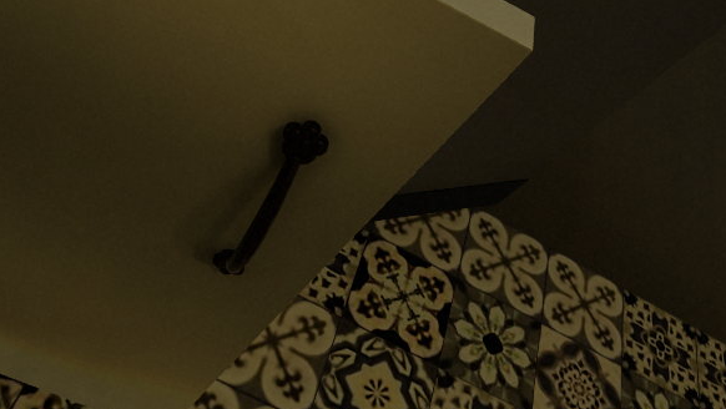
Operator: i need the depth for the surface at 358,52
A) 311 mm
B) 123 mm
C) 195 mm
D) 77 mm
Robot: C) 195 mm
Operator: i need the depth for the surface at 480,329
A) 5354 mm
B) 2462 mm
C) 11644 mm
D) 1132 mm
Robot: D) 1132 mm
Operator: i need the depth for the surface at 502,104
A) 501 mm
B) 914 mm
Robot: B) 914 mm
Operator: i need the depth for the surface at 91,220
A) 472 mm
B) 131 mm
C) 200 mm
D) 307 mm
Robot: D) 307 mm
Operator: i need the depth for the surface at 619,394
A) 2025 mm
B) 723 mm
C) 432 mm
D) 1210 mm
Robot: D) 1210 mm
